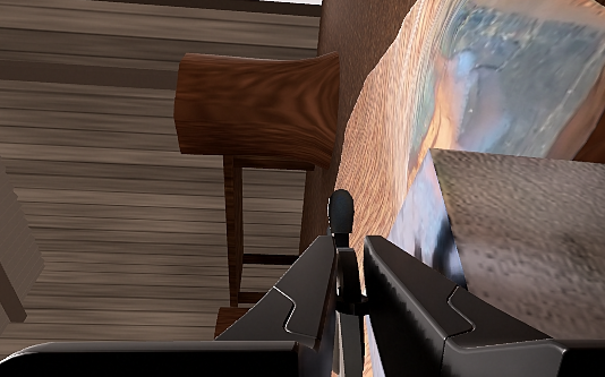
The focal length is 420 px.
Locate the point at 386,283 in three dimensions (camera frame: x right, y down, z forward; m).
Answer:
(0.017, 0.019, 0.085)

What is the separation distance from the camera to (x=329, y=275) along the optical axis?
0.266ft

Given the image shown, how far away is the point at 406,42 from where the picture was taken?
39.4 cm

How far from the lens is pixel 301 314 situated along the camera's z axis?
0.216ft

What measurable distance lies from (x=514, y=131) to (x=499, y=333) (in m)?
0.21

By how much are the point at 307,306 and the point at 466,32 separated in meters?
0.23

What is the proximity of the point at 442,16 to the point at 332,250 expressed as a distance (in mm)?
243

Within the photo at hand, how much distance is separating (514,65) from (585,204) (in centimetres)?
10.8

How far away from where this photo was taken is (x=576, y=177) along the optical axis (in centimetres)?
15.3

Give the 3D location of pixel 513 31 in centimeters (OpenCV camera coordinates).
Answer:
(11.4, -8.4, 22.5)

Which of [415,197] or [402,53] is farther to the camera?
[402,53]

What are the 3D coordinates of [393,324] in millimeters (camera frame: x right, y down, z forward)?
(18, 27, 81)

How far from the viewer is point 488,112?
24.4 centimetres

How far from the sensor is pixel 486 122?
0.25 meters

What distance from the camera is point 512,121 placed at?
0.773 ft

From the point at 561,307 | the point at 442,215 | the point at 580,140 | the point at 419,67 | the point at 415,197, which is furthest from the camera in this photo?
the point at 419,67

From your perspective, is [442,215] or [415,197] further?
[415,197]

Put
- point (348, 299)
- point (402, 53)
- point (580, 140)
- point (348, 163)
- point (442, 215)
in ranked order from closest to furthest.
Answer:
point (348, 299), point (442, 215), point (580, 140), point (402, 53), point (348, 163)

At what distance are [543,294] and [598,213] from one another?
0.05 meters

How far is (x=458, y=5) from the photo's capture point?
0.26 m

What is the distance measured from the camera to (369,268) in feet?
0.32

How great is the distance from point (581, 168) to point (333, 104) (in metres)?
1.93

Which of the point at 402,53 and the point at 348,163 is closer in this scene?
the point at 402,53
